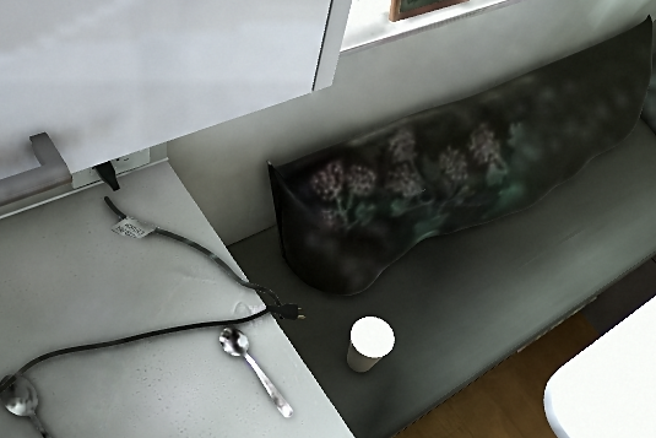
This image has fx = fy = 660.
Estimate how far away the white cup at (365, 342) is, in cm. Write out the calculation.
True size ≈ 8.7 cm
Edges: (351, 328), (381, 358)
Size in the image = √((381 − 351)² + (358 − 328)²) = 42 px
Distance = focal length × true size / size in the image = 660 × 8.7 / 42 = 136.7 cm
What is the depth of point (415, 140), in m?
1.45
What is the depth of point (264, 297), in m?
1.43
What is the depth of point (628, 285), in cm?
208.0
